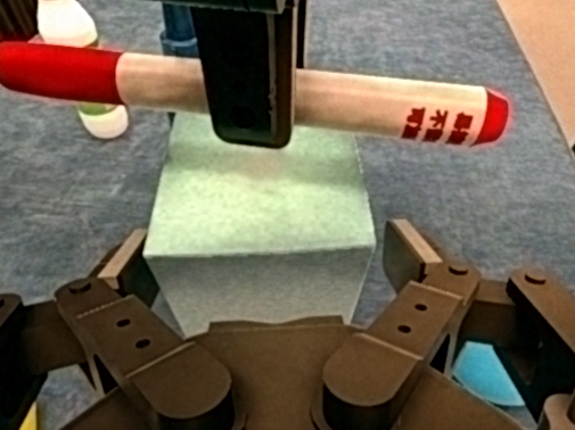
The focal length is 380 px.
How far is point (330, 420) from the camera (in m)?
0.060
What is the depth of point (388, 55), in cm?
46.5
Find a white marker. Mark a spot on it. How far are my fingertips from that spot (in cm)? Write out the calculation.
Where the fingertips would meet: at (273, 241), depth: about 15.4 cm
White marker: at (486, 123), depth: about 10.1 cm
Ahead = object depth - fingertip depth = 10.1 - 15.4 = -5.3 cm
Right of the fingertips: about 6.0 cm
Down from the fingertips: about -3.1 cm
Straight-line distance = sqrt(ahead^2 + right^2 + down^2) = sqrt((-5.3)^2 + 6.0^2 + (-3.1)^2) = 8.6 cm
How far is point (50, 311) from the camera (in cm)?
9.9
